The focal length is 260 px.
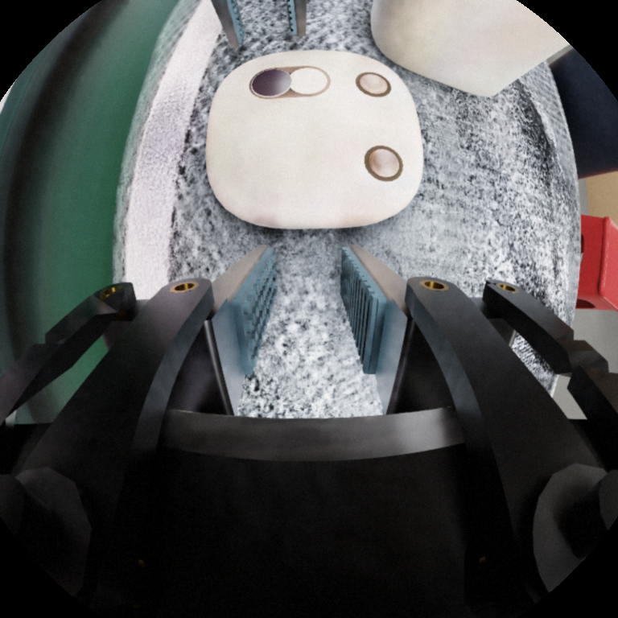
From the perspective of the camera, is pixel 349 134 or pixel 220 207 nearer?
pixel 349 134

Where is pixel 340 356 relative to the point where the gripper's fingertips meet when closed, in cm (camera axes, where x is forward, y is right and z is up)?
(3.0, 1.8, -4.4)

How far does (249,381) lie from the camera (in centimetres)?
14.5

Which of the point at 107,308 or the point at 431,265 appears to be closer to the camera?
the point at 107,308

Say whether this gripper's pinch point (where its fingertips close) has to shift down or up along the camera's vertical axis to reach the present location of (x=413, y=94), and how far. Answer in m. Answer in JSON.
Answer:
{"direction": "up", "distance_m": 0.119}

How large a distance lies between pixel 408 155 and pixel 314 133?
4.8 cm

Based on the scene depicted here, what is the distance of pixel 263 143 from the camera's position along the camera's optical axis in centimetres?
10.6

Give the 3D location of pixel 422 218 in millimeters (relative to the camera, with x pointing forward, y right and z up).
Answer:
(128, 63, 51)

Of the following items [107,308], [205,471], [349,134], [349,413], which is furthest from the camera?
[349,413]

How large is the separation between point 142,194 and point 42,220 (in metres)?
0.156

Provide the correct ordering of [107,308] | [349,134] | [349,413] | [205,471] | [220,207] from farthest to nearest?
1. [349,413]
2. [220,207]
3. [349,134]
4. [107,308]
5. [205,471]

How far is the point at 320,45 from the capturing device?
0.106 metres

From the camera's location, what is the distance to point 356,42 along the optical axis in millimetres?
105

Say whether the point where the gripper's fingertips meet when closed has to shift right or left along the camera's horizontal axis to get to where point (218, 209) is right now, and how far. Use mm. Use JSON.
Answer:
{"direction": "left", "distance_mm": 50}

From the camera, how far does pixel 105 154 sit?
13.3 cm

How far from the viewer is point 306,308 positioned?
13.8 cm

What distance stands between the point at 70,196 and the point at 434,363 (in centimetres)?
27.2

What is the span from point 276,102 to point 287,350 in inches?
5.27

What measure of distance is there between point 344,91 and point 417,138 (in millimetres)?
45

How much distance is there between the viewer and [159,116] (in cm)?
11.5

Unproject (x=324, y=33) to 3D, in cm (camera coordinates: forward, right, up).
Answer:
(10.4, 1.1, 19.1)

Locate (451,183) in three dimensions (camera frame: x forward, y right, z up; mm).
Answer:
(124, 85, 75)

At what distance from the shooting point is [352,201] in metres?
0.109

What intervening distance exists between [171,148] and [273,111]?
0.228 feet

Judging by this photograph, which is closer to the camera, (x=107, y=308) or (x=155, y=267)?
(x=107, y=308)

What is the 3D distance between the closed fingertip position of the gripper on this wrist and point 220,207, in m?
0.064

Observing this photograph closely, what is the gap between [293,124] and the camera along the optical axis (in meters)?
0.105
